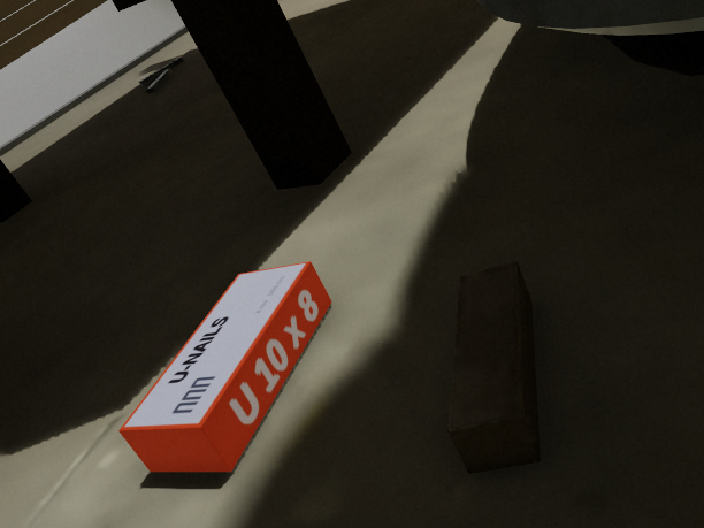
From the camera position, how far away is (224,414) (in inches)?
11.29

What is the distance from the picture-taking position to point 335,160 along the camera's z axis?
51.1 cm

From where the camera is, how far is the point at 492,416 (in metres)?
0.225

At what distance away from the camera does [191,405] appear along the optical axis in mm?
290

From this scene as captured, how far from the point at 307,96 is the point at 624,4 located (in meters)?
0.237

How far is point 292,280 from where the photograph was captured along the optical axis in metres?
0.343

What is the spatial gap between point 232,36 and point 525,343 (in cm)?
28.3

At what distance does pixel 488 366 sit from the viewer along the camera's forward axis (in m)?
0.245

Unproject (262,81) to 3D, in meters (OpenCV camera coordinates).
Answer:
(-0.053, -0.108, 0.466)

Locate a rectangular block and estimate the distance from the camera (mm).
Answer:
(480, 433), 226 mm

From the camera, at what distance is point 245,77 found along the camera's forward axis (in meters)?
0.472

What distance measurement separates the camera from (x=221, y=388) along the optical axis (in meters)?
0.291

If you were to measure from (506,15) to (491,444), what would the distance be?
217 millimetres

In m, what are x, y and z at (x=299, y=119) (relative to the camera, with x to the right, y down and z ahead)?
(-0.033, -0.090, 0.486)
